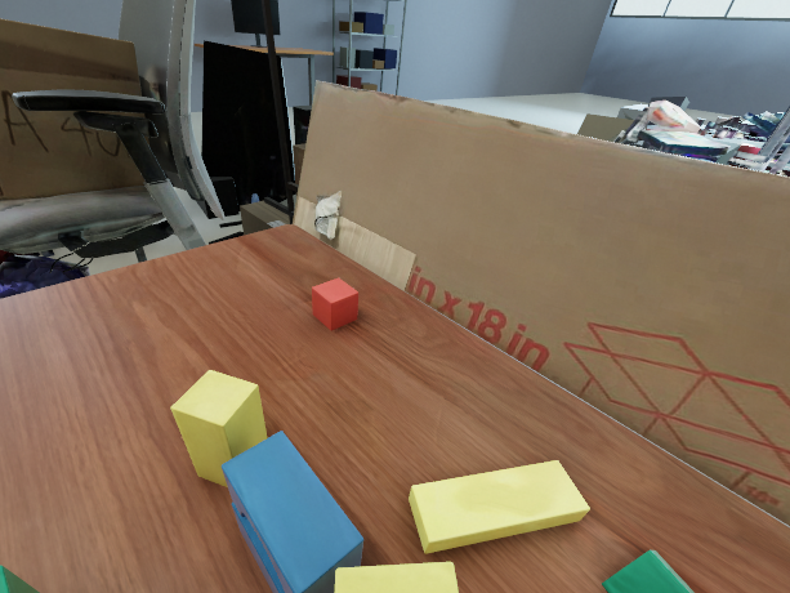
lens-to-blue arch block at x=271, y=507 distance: 143 mm
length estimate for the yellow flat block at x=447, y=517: 91 mm
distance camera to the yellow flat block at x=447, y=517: 187 mm
